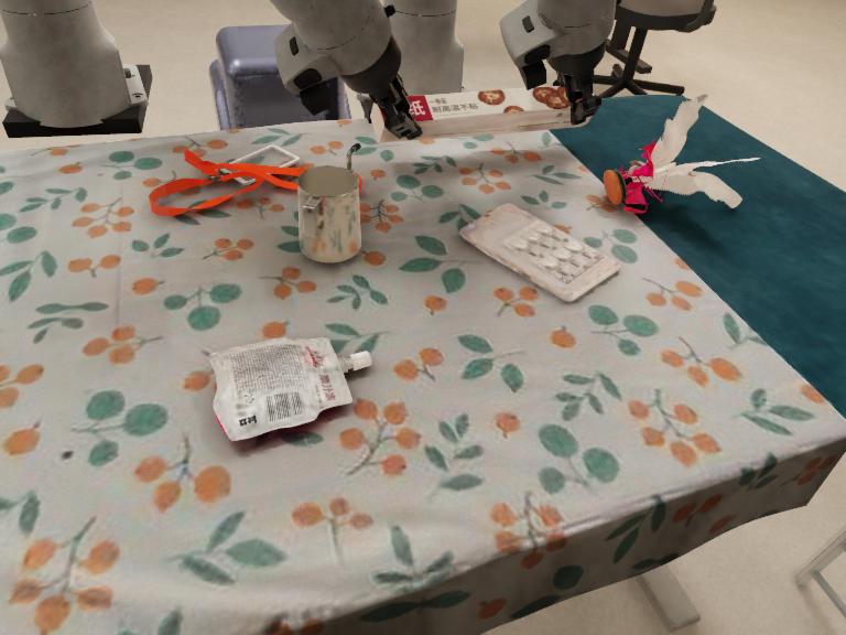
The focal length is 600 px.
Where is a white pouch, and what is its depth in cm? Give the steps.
Pixel: (253, 374)
Edges: (213, 399), (353, 364)
Size in pixels = √((353 − 213)² + (399 − 364)²) = 144 px
Actual size ≈ 12.3 cm
Distance from the camera = focal length × actual size / size in pixels = 600 × 12.3 / 144 = 51.2 cm
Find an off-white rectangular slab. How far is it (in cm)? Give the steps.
Pixel: (498, 228)
Edges: (478, 218), (596, 284)
Size in pixels = √((596 − 478)² + (284 − 218)²) = 135 px
Actual size ≈ 16.6 cm
Distance from the camera = focal length × actual size / size in pixels = 600 × 16.6 / 135 = 73.8 cm
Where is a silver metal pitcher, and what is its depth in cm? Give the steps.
Pixel: (327, 218)
Edges: (328, 165), (328, 262)
Size in pixels = 262 − 165 = 97 px
Actual size ≈ 10.6 cm
Distance from the camera = focal length × actual size / size in pixels = 600 × 10.6 / 97 = 65.6 cm
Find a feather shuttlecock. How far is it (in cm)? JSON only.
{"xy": [676, 182], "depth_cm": 80.8}
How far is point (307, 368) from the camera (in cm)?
53.0
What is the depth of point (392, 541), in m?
0.43
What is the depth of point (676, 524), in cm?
51.4
